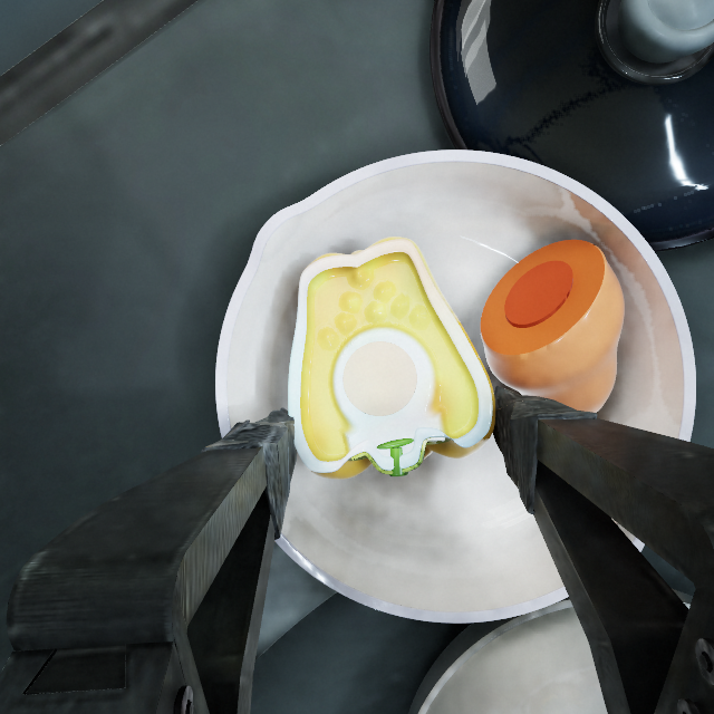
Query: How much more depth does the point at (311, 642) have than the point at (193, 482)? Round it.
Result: 8 centimeters.
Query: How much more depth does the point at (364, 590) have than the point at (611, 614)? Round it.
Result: 5 centimeters.
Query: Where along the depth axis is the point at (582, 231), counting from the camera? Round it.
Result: 15 centimeters.
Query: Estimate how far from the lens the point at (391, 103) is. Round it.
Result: 17 centimeters.
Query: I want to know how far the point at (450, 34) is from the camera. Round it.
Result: 16 centimeters.
